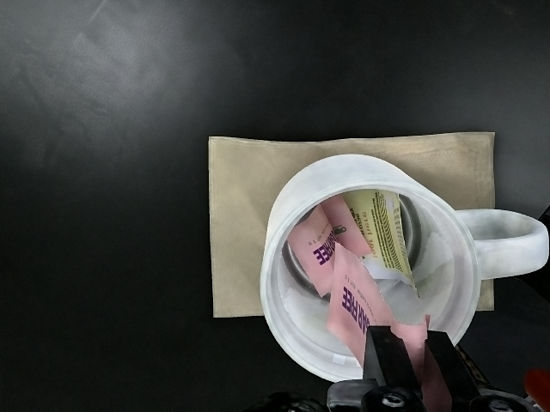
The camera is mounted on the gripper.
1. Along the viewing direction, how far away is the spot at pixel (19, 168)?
approx. 14.2 inches
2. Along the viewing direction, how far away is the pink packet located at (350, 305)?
approx. 8.6 inches
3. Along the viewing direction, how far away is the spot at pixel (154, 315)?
approx. 14.9 inches
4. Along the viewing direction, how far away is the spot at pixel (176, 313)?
approx. 14.9 inches
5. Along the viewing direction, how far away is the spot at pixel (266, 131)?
approx. 13.9 inches
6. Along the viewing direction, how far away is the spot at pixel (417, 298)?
approx. 11.8 inches
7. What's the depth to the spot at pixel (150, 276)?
approx. 14.7 inches
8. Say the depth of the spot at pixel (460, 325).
approx. 10.0 inches
